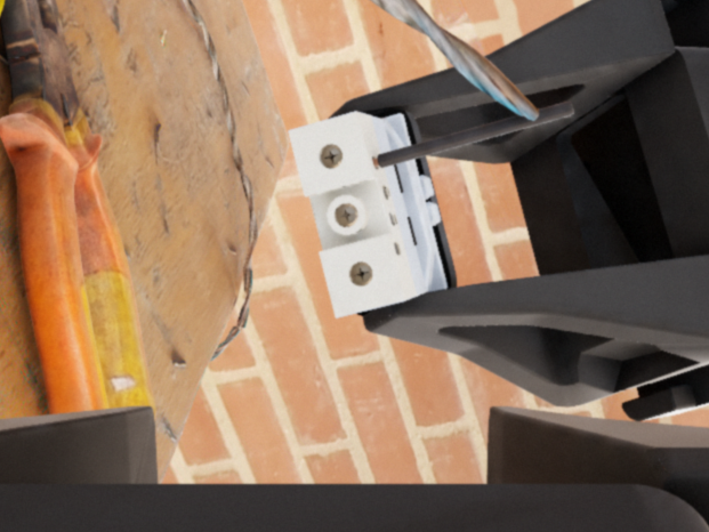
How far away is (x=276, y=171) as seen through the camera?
2.725 feet

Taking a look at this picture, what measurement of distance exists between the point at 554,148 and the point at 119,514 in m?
0.255

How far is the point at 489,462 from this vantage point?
0.493 feet

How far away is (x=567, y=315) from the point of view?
25.2 cm

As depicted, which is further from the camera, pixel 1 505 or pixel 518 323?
pixel 518 323

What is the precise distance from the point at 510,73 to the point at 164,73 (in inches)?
16.51

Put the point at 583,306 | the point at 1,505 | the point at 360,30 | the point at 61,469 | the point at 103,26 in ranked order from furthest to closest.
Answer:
the point at 360,30 > the point at 103,26 > the point at 583,306 > the point at 61,469 > the point at 1,505

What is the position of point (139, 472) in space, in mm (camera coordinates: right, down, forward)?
(-25, 24, 142)

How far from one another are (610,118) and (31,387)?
241mm

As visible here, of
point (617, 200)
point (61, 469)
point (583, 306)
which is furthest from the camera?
point (617, 200)

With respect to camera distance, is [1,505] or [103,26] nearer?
[1,505]

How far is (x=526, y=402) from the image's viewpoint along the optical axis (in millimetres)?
1197

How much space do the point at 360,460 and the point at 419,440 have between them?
6.8 centimetres

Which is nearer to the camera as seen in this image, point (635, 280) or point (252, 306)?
point (635, 280)

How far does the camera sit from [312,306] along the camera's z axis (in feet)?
3.804

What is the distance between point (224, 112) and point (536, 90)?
49.0 cm

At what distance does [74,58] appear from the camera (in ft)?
1.787

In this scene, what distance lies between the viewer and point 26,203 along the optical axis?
453 millimetres

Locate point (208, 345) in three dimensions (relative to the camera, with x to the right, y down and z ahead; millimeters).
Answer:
(-77, 42, 635)

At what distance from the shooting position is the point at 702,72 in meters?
0.274

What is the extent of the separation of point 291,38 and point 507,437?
914mm

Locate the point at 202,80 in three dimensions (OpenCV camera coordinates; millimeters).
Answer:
(-90, -110, 715)

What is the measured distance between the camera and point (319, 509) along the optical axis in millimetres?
71
